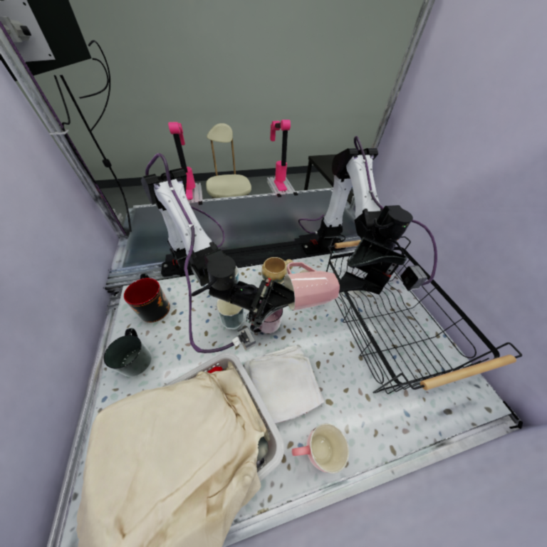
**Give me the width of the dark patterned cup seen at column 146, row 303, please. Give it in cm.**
15.0 centimetres

